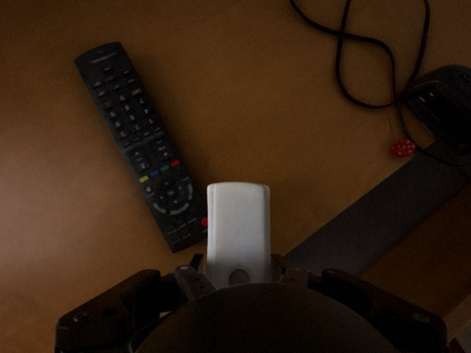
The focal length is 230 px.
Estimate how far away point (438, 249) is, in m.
0.41
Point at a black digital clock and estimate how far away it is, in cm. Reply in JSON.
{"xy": [455, 94], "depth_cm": 22.9}
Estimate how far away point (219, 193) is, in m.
0.17
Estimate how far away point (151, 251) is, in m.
0.23
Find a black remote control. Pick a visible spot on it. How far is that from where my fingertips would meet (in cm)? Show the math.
Where the fingertips would meet: at (236, 265), depth ≈ 18.2 cm
Black remote control: at (147, 132), depth ≈ 21.5 cm
Ahead = object depth - fingertip depth = 21.5 - 18.2 = 3.3 cm
Right of the fingertips ≈ -8.3 cm
Down from the fingertips ≈ -11.3 cm
Distance = √(ahead² + right² + down²) = √(3.3² + (-8.3)² + (-11.3)²) = 14.4 cm
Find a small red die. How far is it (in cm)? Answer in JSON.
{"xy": [402, 148], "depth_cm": 24.7}
